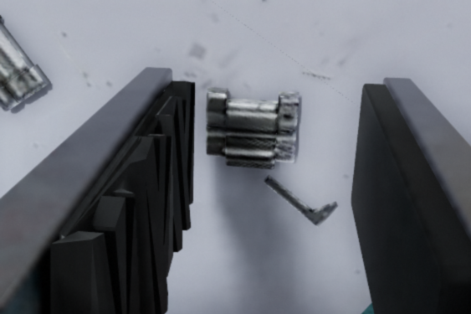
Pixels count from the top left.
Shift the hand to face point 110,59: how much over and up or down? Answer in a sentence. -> You'd go 0.032 m left and 0.005 m up.
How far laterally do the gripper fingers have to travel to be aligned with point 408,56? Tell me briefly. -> Looks like 0.024 m right.
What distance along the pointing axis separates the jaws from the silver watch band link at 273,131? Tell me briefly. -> Looks like 0.026 m.
